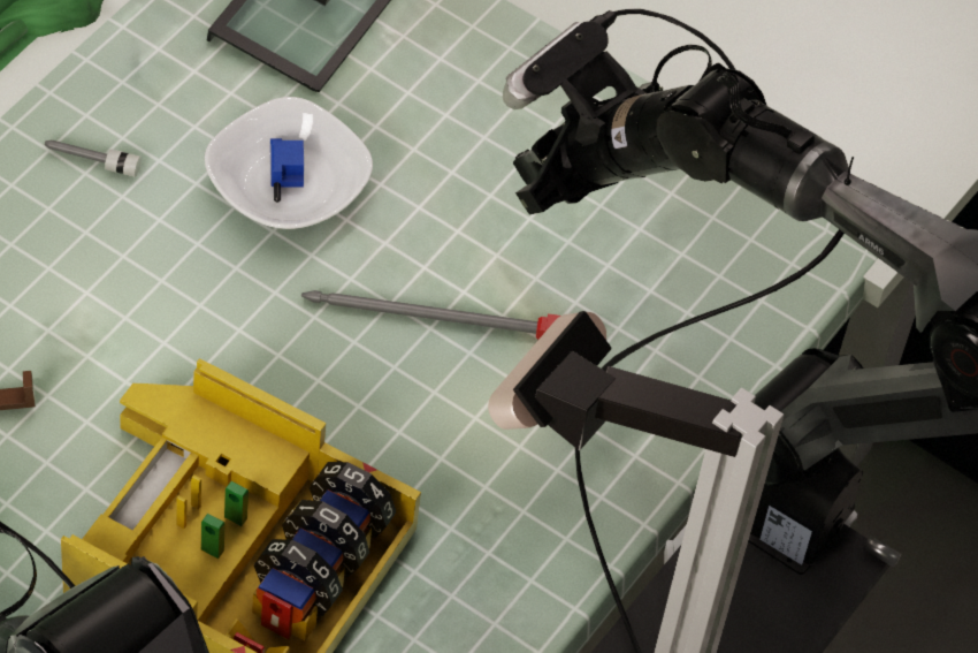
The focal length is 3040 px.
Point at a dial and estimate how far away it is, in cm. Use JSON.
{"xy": [338, 480], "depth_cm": 226.3}
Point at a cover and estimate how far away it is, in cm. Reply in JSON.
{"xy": [307, 19], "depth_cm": 262.2}
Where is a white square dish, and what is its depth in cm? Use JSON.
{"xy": [345, 176], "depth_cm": 250.8}
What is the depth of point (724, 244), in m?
2.509
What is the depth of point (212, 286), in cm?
245.1
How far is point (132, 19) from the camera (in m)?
2.622
